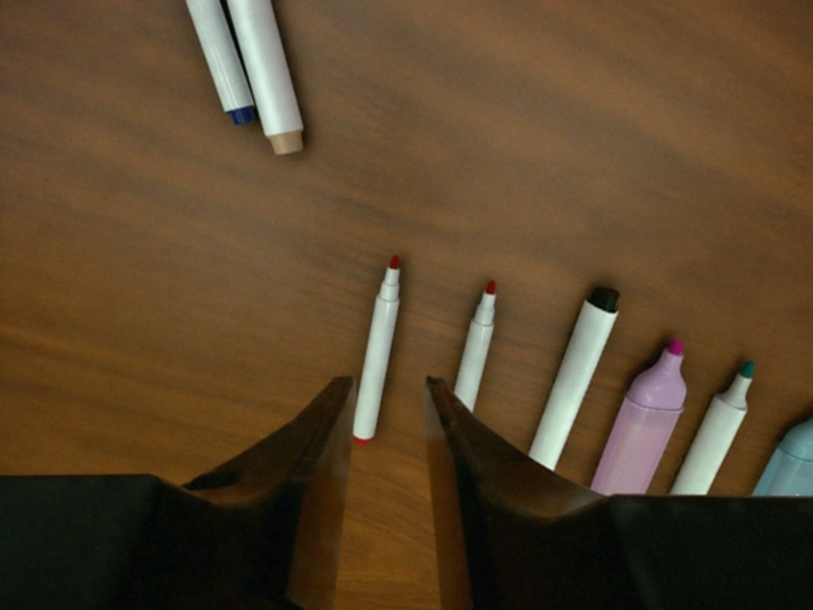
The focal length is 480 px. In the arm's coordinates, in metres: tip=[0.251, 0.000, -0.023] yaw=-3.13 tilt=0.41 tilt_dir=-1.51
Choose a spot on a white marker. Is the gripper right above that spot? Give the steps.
White marker: pixel (267, 40)
Spot straight below the gripper: (391, 303)
Gap right in the picture ≈ -0.039 m
Gap up in the picture ≈ 0.088 m
Picture right, in the arm's axes = (cos(yaw), sin(yaw)) = (cos(-3.13), sin(-3.13)) = (-1.000, -0.012)
Picture up, in the arm's axes = (-sin(yaw), cos(yaw)) = (0.012, -1.000)
Move = gap right × picture right + gap up × picture up = -0.039 × (-1.000, -0.012) + 0.088 × (0.012, -1.000) = (0.040, -0.088) m
Goal = tip + move = (0.251, 0.000) + (0.040, -0.088) = (0.291, -0.088) m
Length of the move = √(0.040² + (-0.088)²) = 0.097 m
Lined up (within 0.02 m)? 0.097 ≥ 0.02, so no
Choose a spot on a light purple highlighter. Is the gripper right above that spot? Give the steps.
Light purple highlighter: pixel (647, 446)
Spot straight below the gripper: (391, 303)
Gap right in the picture ≈ 0.111 m
Gap up in the picture ≈ -0.064 m
Picture right, in the arm's axes = (cos(yaw), sin(yaw)) = (cos(-3.13), sin(-3.13)) = (-1.000, -0.012)
Picture up, in the arm's axes = (-sin(yaw), cos(yaw)) = (0.012, -1.000)
Move = gap right × picture right + gap up × picture up = 0.111 × (-1.000, -0.012) + (-0.064) × (0.012, -1.000) = (-0.112, 0.063) m
Goal = tip + move = (0.251, 0.000) + (-0.112, 0.063) = (0.139, 0.063) m
Length of the move = √((-0.112)² + 0.063²) = 0.129 m
Lined up (within 0.02 m)? 0.129 ≥ 0.02, so no
